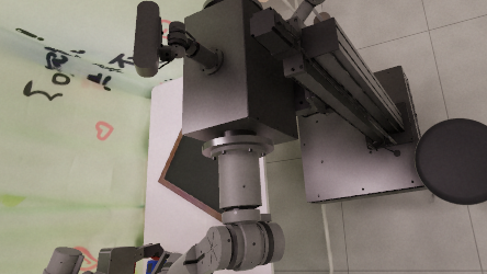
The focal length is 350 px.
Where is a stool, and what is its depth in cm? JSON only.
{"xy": [478, 161], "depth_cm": 121.2}
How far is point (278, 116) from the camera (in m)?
0.839
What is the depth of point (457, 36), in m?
1.835
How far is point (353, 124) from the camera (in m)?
1.149
